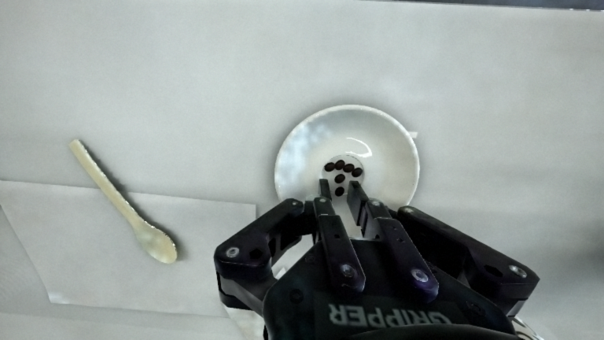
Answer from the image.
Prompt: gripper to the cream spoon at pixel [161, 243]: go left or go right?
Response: Left.

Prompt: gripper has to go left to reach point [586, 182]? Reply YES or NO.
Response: NO

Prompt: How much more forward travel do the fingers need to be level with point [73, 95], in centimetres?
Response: About 1.6 cm, forward only.

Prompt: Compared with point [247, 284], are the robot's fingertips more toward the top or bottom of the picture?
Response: The robot's fingertips are closer to the top edge than point [247, 284].

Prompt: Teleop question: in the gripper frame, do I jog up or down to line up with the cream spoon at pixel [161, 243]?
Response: The gripper should go down.

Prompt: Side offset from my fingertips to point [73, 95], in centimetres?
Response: I'd say 23.2 cm to the left.

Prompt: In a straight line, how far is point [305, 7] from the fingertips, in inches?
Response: My estimate: 5.6 in.

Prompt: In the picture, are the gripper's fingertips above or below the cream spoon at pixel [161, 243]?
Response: In the picture, the gripper's fingertips are above the cream spoon at pixel [161, 243].

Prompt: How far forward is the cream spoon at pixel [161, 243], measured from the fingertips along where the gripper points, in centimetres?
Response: Looks like 0.8 cm.

